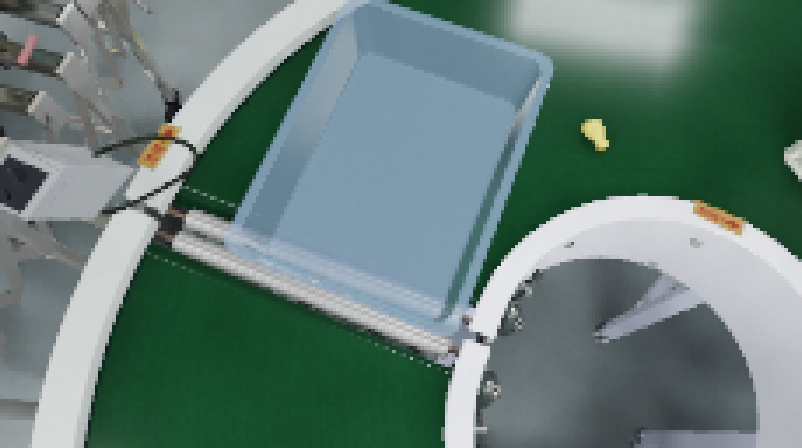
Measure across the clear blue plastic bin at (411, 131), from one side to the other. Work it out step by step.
Physical size ≈ 34.6 cm
Edges: (287, 115), (503, 200)
Apparent size = sqrt((503 - 287)^2 + (200 - 115)^2) = 232 px
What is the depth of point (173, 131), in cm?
102.5
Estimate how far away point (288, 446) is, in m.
0.907
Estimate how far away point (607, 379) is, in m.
1.726
